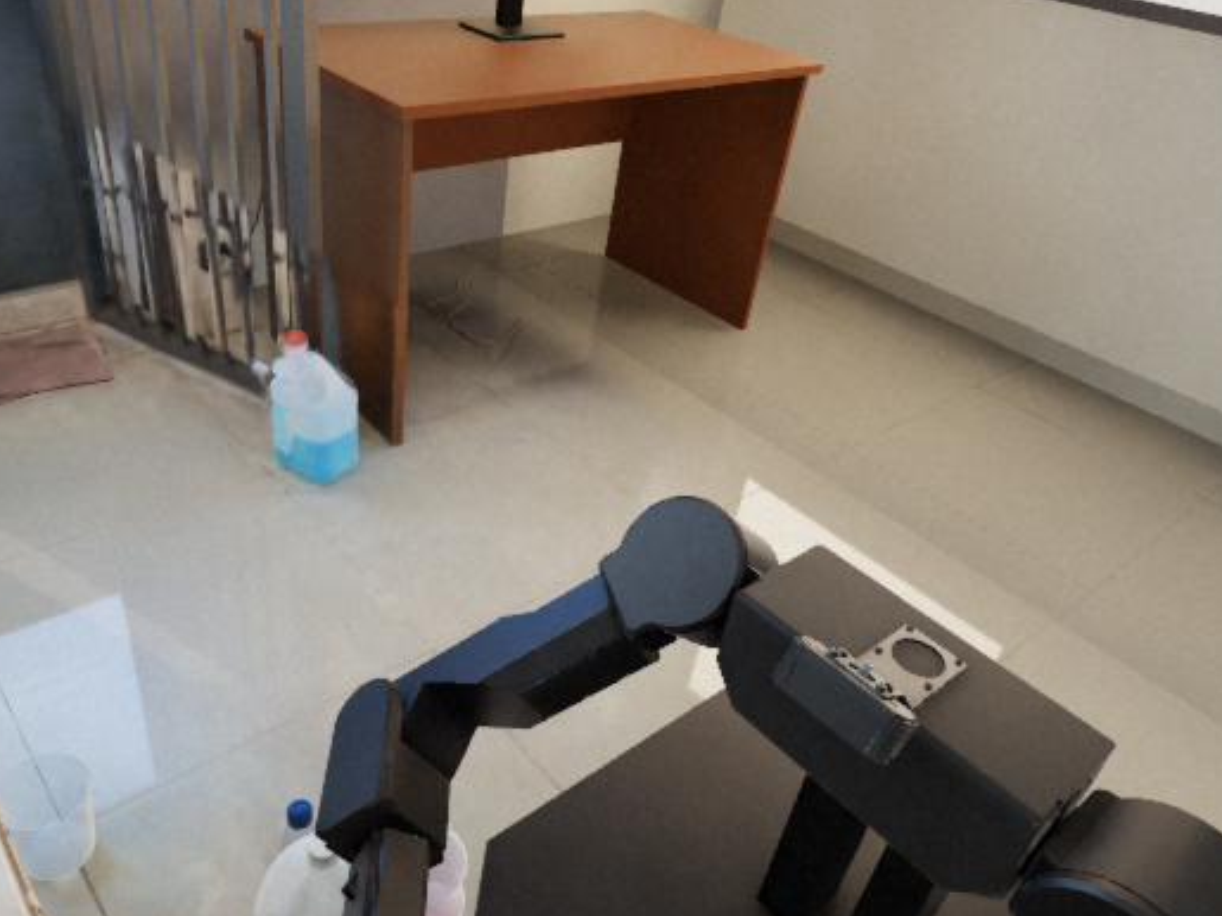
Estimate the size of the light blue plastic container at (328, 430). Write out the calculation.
Physical span ≈ 29.7 cm
Opposite edges: (308, 344), (320, 483)
Span in the image = sqrt((320 - 308)^2 + (483 - 344)^2) = 140 px
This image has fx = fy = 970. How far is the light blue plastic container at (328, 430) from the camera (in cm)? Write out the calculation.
Distance from the camera = focal length * physical span / span in the image = 970 * 29.7 / 140 = 205.8 cm
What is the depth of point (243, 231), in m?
2.001
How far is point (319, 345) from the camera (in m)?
2.035
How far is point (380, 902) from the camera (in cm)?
80.7
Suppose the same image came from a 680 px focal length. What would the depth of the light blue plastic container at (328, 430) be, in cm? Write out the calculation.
Distance from the camera = focal length * physical span / span in the image = 680 * 29.7 / 140 = 144.3 cm
